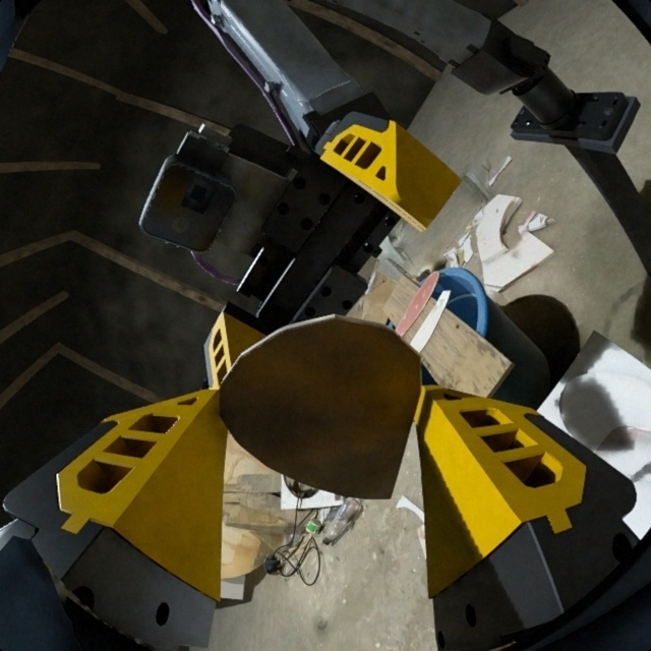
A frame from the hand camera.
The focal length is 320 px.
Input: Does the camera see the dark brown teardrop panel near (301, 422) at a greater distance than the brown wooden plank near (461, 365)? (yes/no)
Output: no
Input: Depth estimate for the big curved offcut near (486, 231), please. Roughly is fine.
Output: 93 cm
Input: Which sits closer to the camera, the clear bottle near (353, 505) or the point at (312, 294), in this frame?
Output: the point at (312, 294)
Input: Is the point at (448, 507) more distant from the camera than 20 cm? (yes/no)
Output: no
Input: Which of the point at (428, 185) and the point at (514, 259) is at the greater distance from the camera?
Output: the point at (514, 259)
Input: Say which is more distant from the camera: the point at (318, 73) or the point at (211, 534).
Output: the point at (318, 73)
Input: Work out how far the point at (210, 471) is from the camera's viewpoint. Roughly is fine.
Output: 8 cm
